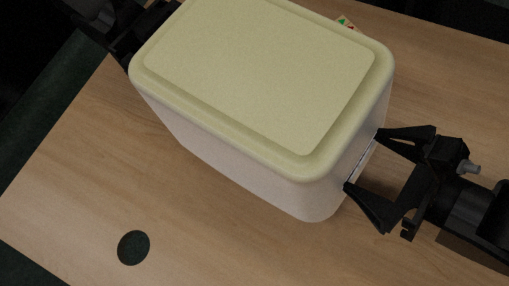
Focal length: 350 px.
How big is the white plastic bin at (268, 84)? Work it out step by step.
True span ≈ 26.7 cm
Edge pixels: (161, 24), (373, 151)
Apparent span = √((373 − 161)² + (151 − 24)²) = 247 px
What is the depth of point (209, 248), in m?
0.478
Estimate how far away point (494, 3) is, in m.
1.343
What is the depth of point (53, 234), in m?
0.514
